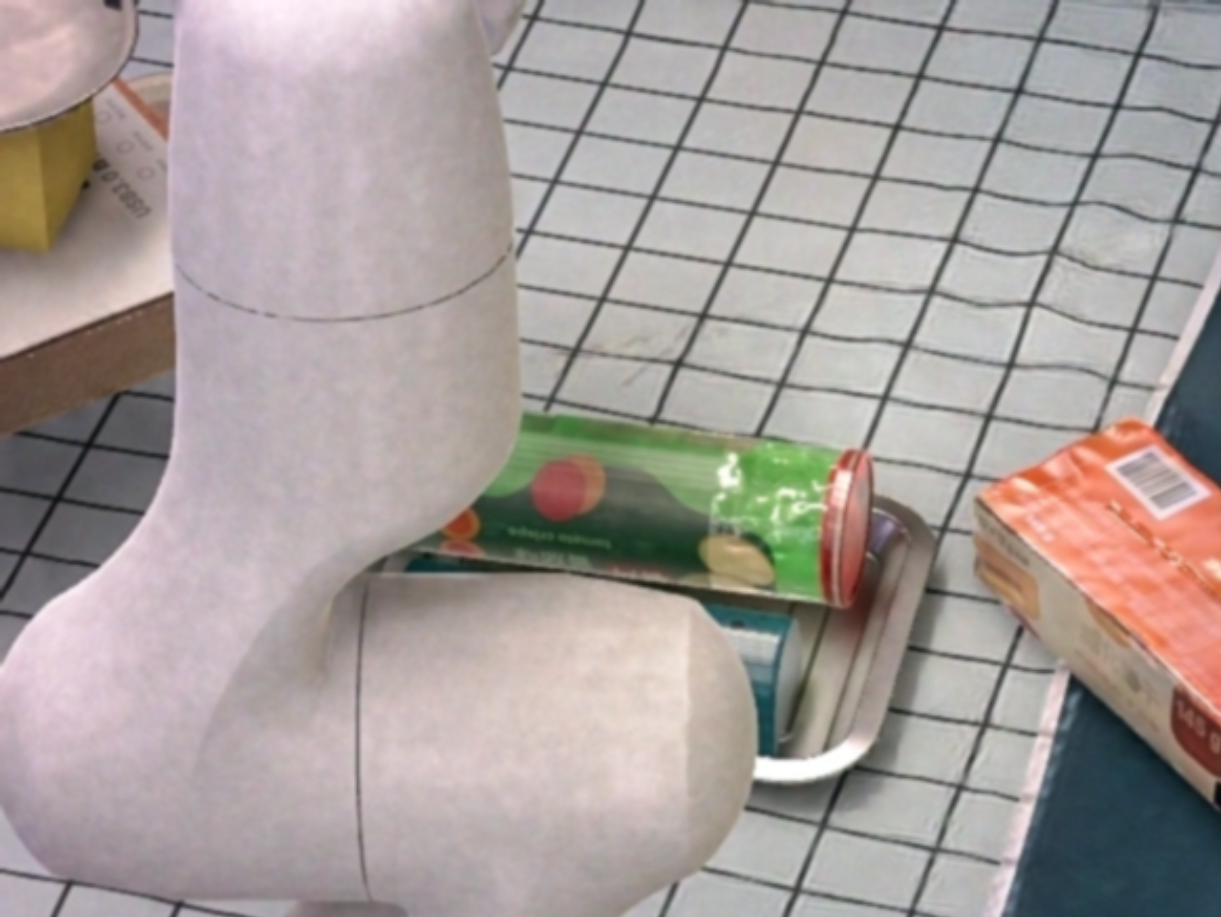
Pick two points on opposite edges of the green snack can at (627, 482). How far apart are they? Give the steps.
Real size ≈ 6.4 cm
Edge pixels: (616, 576), (635, 424)
Size in the image = √((635 − 616)² + (576 − 424)²) = 153 px
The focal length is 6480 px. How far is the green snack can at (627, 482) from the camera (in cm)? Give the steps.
Depth = focal length × real size ÷ size in the image = 6480 × 6.4 ÷ 153 = 271.1 cm
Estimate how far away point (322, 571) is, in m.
2.077
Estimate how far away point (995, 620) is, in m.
2.718
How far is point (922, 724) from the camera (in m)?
2.670
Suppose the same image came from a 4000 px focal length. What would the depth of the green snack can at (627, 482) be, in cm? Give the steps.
Depth = focal length × real size ÷ size in the image = 4000 × 6.4 ÷ 153 = 167.3 cm
